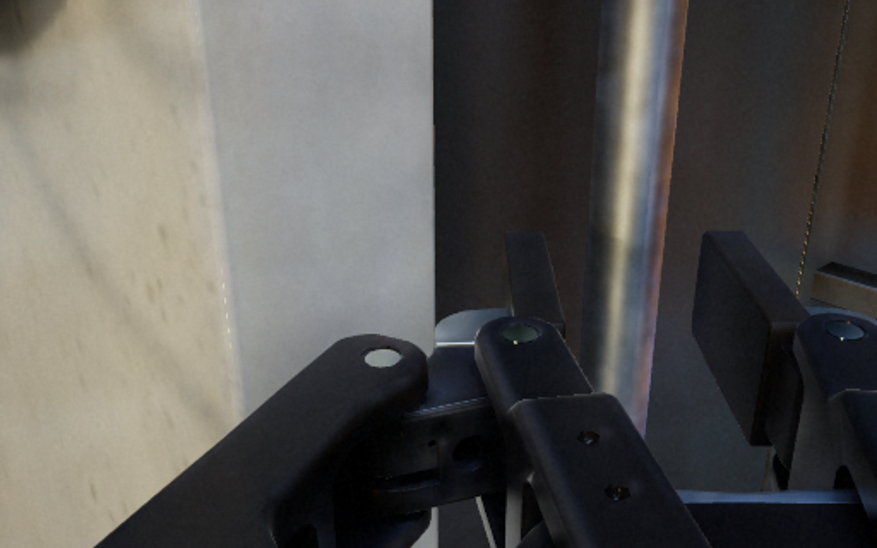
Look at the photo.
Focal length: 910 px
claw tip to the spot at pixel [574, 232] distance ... 4.3 cm
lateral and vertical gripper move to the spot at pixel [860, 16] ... 9.2 cm right, then 2.7 cm up
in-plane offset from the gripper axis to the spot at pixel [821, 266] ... 9.6 cm right, then 5.5 cm down
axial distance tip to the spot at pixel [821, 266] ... 13.0 cm
